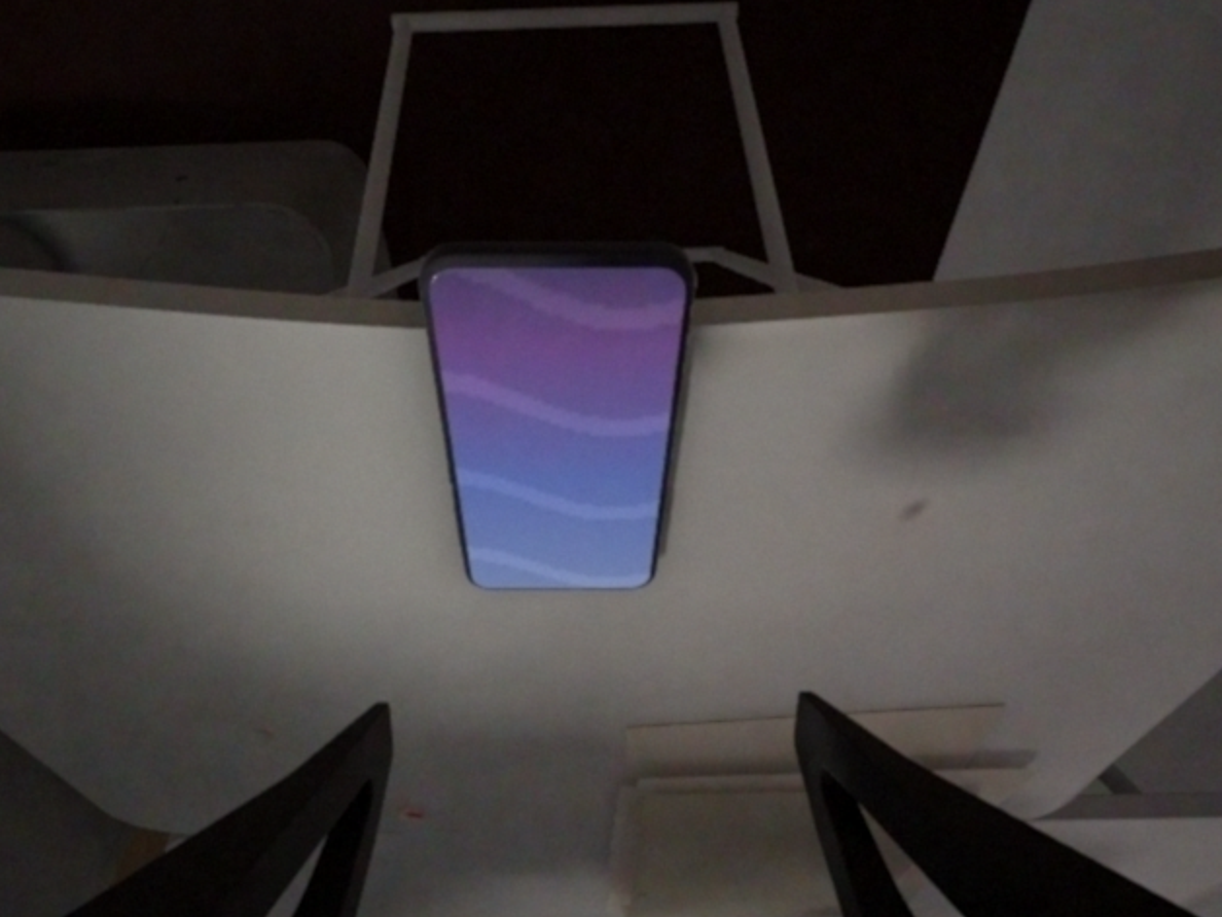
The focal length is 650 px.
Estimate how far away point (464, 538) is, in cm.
22.3
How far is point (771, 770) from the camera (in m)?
0.360
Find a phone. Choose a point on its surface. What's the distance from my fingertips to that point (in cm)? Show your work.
Where the fingertips would meet: pixel (592, 720), depth ≈ 14.4 cm
Phone: pixel (526, 409), depth ≈ 18.7 cm
Ahead = object depth - fingertip depth = 18.7 - 14.4 = 4.3 cm
Right of the fingertips ≈ -1.8 cm
Down from the fingertips ≈ -6.6 cm
Distance = sqrt(ahead^2 + right^2 + down^2) = sqrt(4.3^2 + (-1.8)^2 + (-6.6)^2) = 8.1 cm
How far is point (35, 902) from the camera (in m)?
0.417
